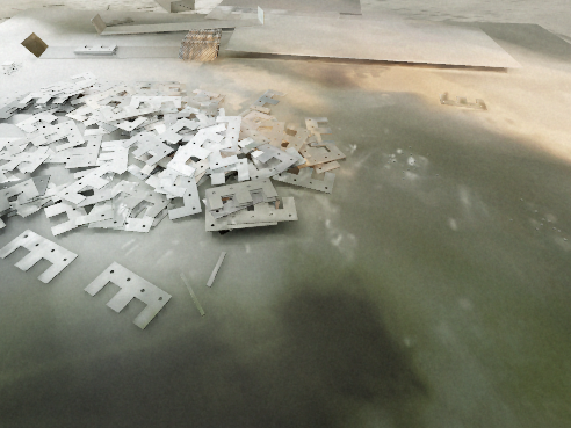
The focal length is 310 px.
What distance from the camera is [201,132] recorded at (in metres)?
0.560

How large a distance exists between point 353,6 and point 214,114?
94.1cm

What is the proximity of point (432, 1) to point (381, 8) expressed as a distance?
26.9 cm

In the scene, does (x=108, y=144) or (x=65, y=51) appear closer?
(x=108, y=144)

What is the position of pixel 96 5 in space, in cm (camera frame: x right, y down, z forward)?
(-72.5, -79.9, 118.0)

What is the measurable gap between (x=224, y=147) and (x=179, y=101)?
0.710ft

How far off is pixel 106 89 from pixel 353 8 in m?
0.990

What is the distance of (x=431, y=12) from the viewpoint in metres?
1.240

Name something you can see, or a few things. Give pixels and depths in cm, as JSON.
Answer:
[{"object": "grey hinge leaf", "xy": [129, 291], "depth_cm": 38.8}, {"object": "piled hinge leaf", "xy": [235, 130], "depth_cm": 58.1}]

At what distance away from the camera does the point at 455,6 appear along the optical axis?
1.303m

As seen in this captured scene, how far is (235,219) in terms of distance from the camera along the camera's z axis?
449 millimetres

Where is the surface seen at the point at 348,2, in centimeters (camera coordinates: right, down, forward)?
(25.1, -85.4, 127.1)

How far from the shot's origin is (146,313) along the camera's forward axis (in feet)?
1.212

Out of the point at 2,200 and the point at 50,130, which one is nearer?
the point at 2,200

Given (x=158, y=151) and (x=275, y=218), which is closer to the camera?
(x=275, y=218)

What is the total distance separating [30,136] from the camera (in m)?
0.590

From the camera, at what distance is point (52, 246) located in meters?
0.428

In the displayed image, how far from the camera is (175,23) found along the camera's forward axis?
1.029 m
